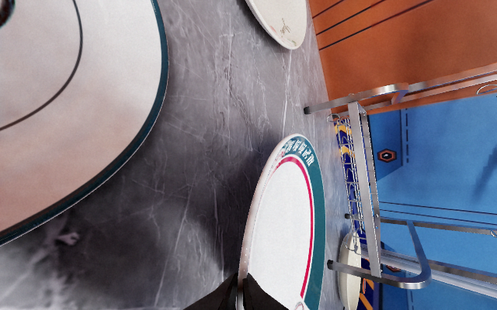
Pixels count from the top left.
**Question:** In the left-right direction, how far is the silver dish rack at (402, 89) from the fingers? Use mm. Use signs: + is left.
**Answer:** -231

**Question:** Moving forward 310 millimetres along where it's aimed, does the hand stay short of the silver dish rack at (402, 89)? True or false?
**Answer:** False

